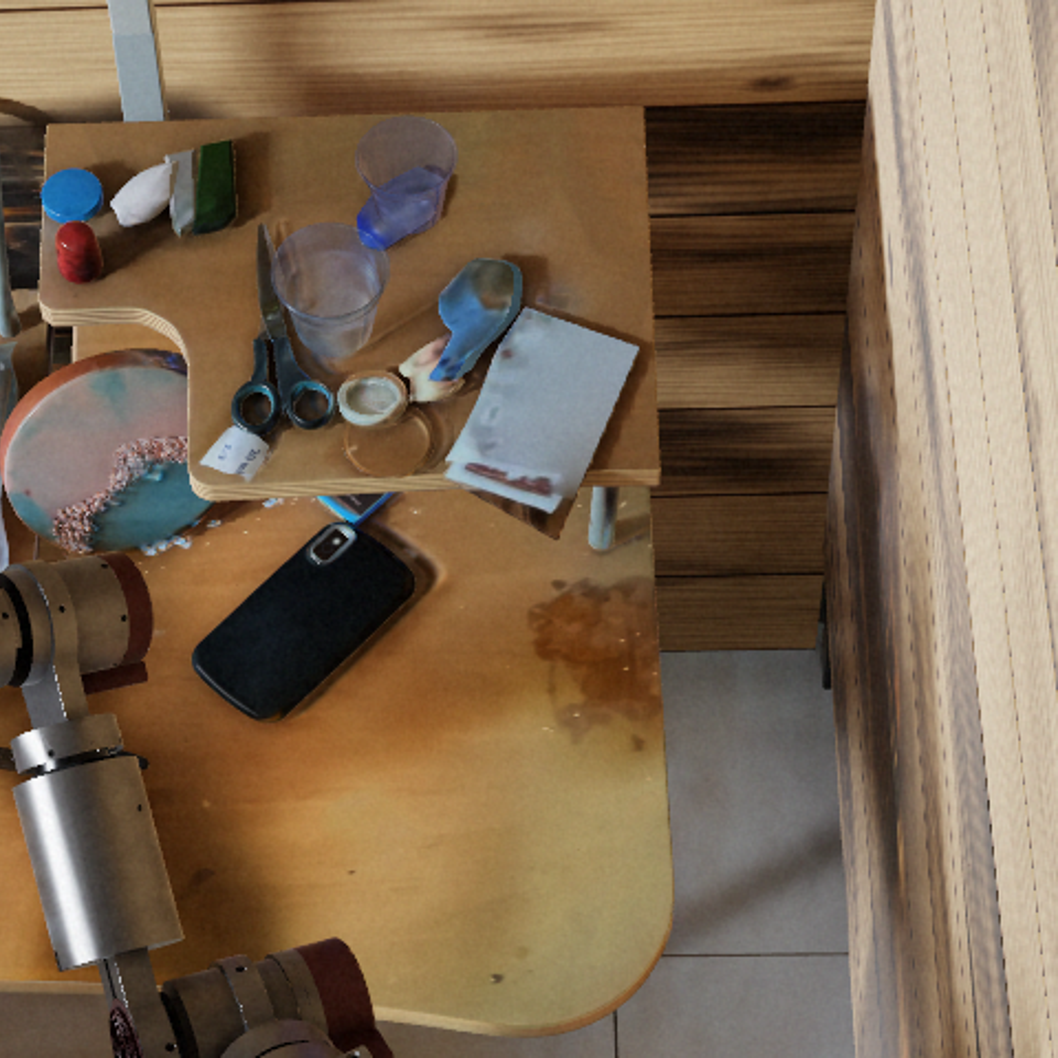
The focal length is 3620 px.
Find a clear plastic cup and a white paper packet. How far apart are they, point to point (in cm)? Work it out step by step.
Clear plastic cup: pixel (325, 316), depth: about 240.5 cm
White paper packet: pixel (547, 446), depth: about 233.2 cm
Difference in the image plane: about 16.6 cm
Depth difference = 240.5 - 233.2 = 7.3 cm
Distance = sqrt(difference in the image plane^2 + depth difference^2) = sqrt(16.6^2 + 7.3^2) = 18.1 cm
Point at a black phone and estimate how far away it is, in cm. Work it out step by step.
Pixel: (272, 635)
Edges: (223, 698), (385, 544)
Apparent size = sqrt((385 - 223)^2 + (698 - 544)^2) = 224 px
Actual size: about 15.9 cm
Distance from the camera = focal length * actual size / apparent size = 3620 * 15.9 / 224 = 257.0 cm
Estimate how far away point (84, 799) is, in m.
2.000
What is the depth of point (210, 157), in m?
2.470
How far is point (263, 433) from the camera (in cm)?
235.3
